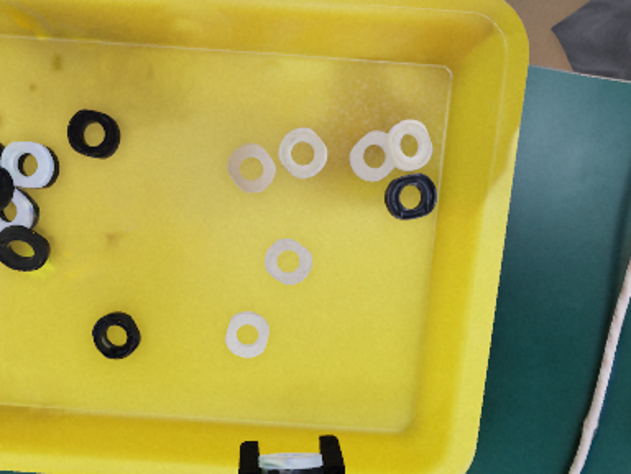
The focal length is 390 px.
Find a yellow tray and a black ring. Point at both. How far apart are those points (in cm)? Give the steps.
Yellow tray: pixel (142, 213), depth ~ 22.4 cm
Black ring: pixel (114, 320), depth ~ 22.2 cm
Gap across the image ~ 6.3 cm
Depth gap = 22.4 - 22.2 = 0.2 cm
Distance = sqrt(gap across the image**2 + depth gap**2) = sqrt(6.3**2 + 0.2**2) = 6.3 cm
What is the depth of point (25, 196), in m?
0.217
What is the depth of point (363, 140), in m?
0.214
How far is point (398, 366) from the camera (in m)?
0.234
